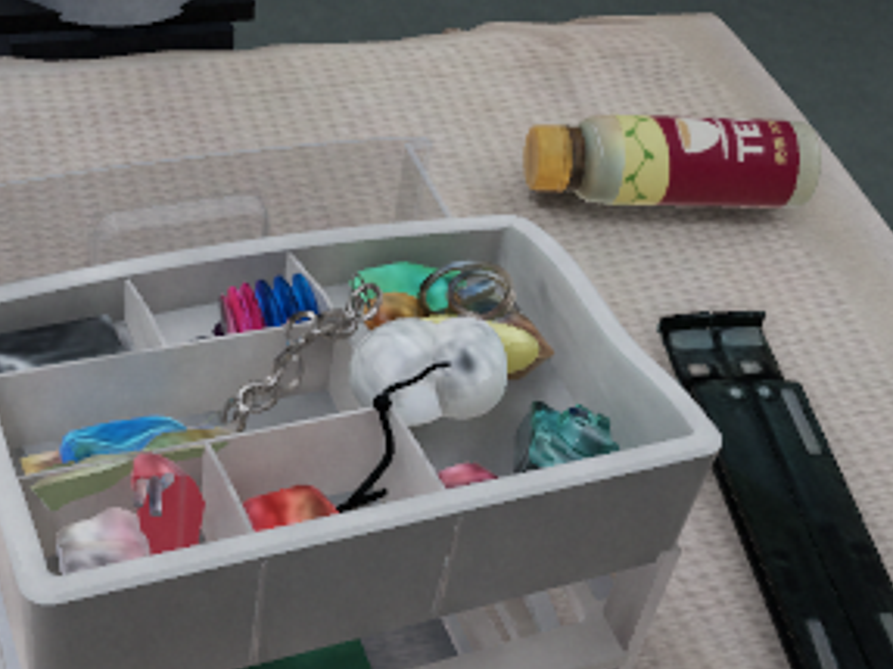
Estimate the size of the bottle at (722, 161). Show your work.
Physical size ≈ 15.3 cm
Edges: (572, 158), (821, 164)
Size in the image = √((821 − 572)² + (164 − 158)²) = 249 px
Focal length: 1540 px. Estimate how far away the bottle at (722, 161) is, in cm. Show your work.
Distance from the camera = focal length × physical size / size in the image = 1540 × 15.3 / 249 = 94.6 cm
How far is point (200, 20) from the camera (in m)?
0.995
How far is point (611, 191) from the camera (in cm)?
90.5
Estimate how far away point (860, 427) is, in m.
0.841
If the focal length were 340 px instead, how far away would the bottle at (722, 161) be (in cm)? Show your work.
Distance from the camera = focal length × physical size / size in the image = 340 × 15.3 / 249 = 20.9 cm
